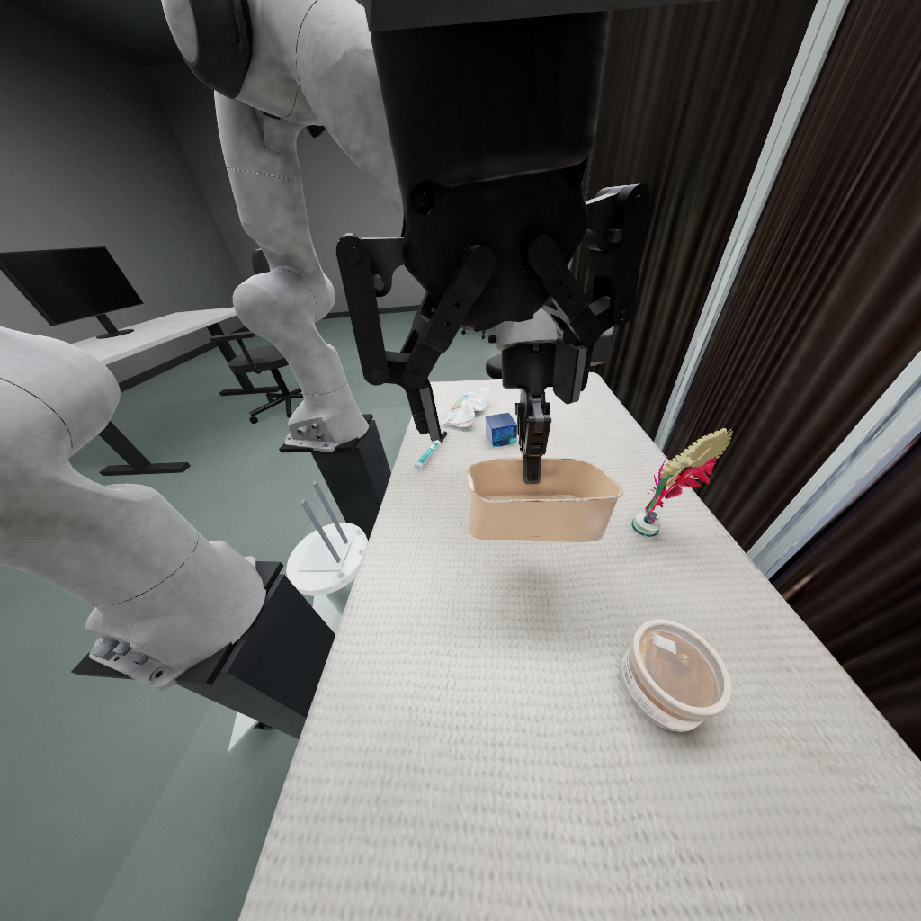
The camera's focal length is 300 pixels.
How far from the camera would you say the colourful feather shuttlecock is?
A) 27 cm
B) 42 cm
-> B) 42 cm
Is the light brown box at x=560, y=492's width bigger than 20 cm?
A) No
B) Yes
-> A) No
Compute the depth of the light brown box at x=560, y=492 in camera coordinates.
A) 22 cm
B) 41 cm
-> B) 41 cm
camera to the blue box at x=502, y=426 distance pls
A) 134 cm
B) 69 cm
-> B) 69 cm
